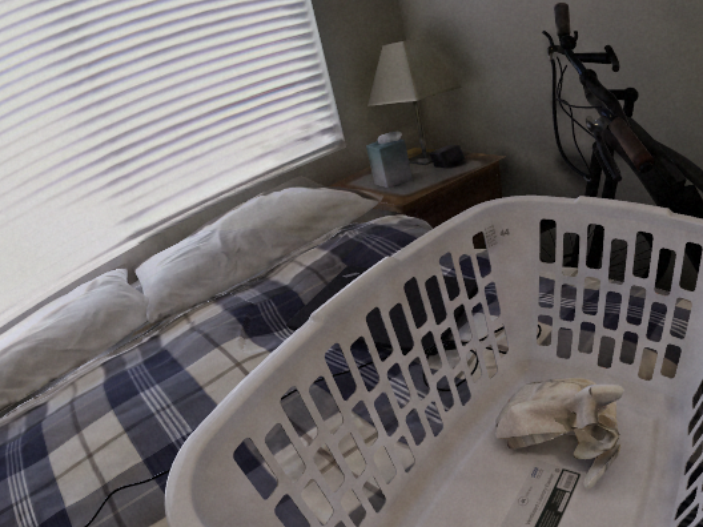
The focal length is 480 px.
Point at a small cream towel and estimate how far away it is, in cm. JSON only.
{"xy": [542, 399], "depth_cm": 54.1}
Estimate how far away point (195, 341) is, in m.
0.913
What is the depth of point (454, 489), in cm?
54.8
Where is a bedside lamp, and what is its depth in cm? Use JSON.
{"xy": [401, 72], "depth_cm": 159.1}
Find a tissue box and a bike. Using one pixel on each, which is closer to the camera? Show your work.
Tissue box: at (396, 172), depth ≈ 165.0 cm
Bike: at (654, 169), depth ≈ 104.2 cm
Comparison: 104.2 < 165.0
Closer: bike
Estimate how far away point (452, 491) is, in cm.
54.6
